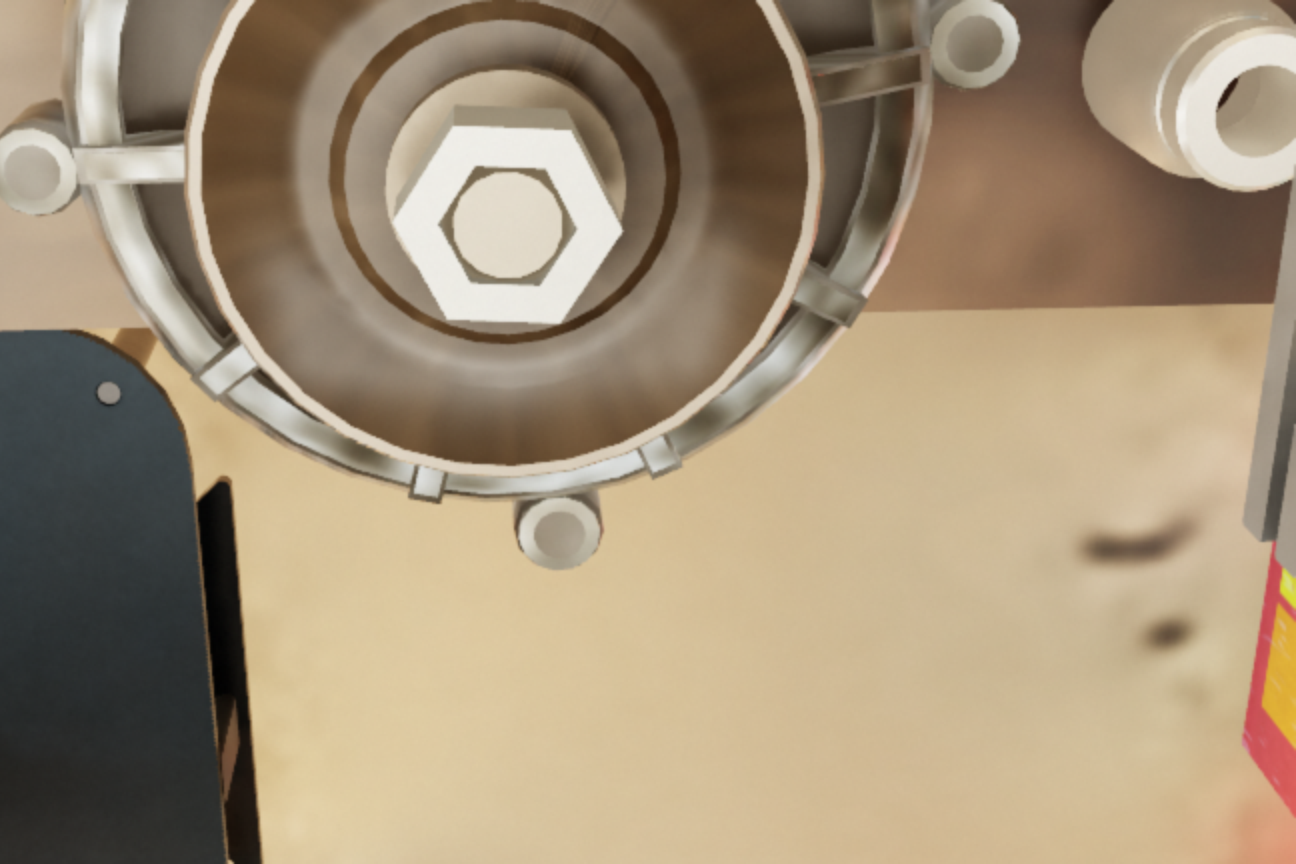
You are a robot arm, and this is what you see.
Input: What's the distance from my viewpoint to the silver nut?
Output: From where the picture was taken, the silver nut is about 0.195 m away.
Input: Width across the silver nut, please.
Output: In reality, the silver nut is 0.024 m wide.
